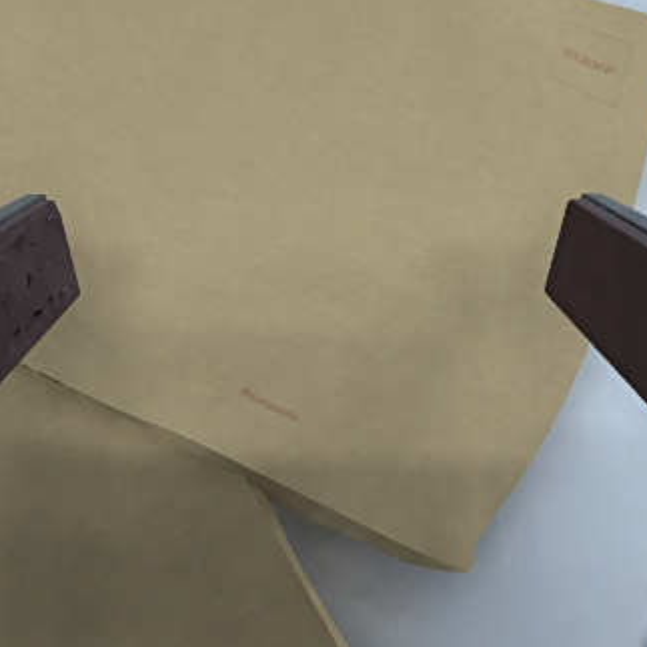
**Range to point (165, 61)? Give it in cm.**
It's 14.0 centimetres away.

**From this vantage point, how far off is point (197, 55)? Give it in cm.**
Roughly 14.1 centimetres from the viewpoint.

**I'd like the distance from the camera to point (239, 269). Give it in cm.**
12.7 centimetres or so.

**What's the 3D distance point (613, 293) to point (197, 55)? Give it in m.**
About 0.123 metres, straight-line.

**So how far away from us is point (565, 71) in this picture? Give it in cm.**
It's 14.2 centimetres away.

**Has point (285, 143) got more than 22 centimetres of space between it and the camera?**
no

